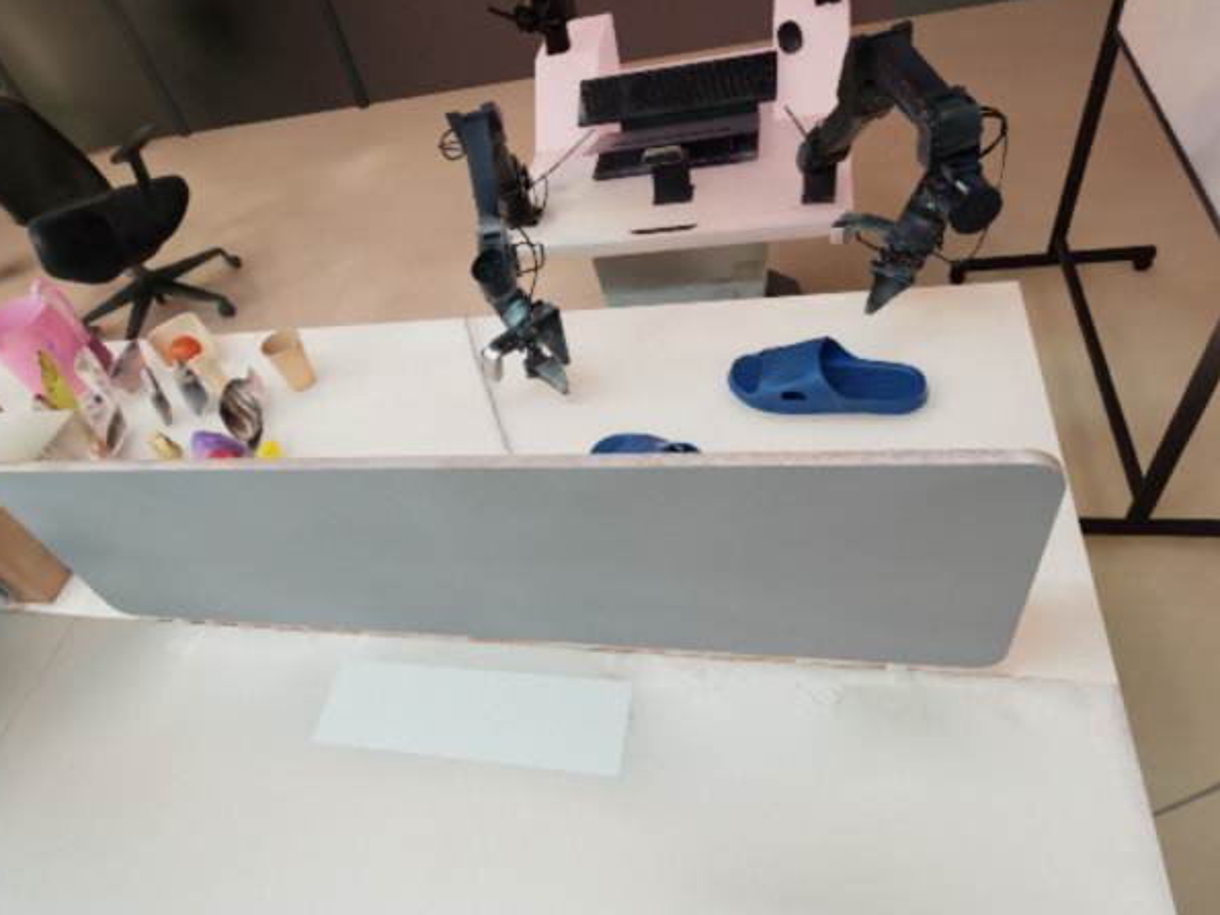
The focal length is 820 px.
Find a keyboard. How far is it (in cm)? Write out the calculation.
Location: (636, 89)
Edges: (578, 109), (776, 79)
Apparent span = √((776 - 578)² + (109 - 79)²) = 200 px
Physical span ≈ 43.6 cm
Distance = focal length · physical span / apparent span = 820 · 43.6 / 200 = 178.8 cm
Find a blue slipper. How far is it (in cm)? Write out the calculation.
Location: (810, 364)
Edges: (728, 375), (924, 375)
Apparent span = 924 - 728 = 196 px
Physical span ≈ 27.5 cm
Distance = focal length · physical span / apparent span = 820 · 27.5 / 196 = 115.1 cm
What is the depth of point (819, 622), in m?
0.88
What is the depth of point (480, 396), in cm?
141.6
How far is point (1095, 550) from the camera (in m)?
1.77
